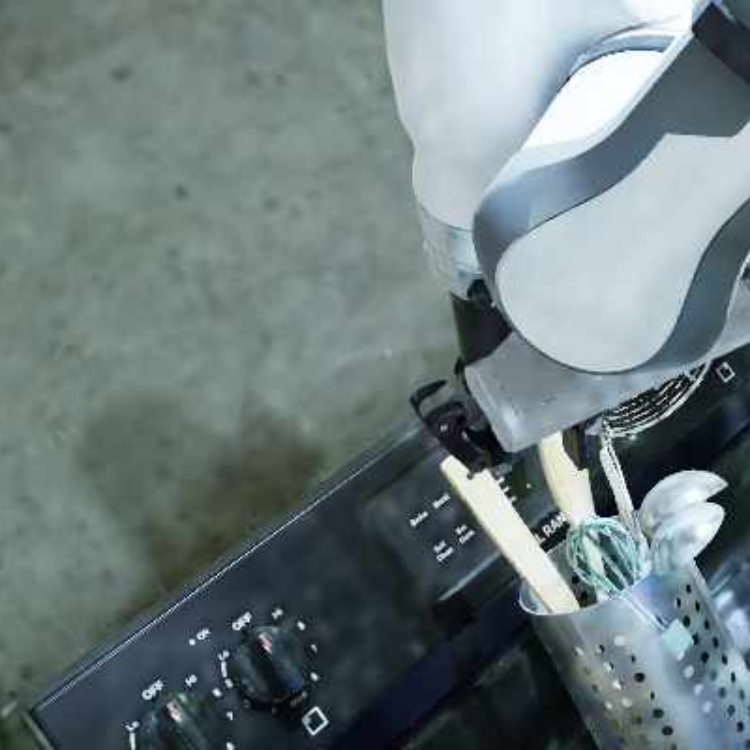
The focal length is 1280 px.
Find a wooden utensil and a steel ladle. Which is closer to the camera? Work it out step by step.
Wooden utensil: at (529, 557), depth ≈ 87.1 cm
Steel ladle: at (696, 535), depth ≈ 79.0 cm
Comparison: 79.0 < 87.1
Closer: steel ladle
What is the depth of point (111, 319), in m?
0.946
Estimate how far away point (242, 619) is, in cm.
87.3
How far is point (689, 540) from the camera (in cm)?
79.1
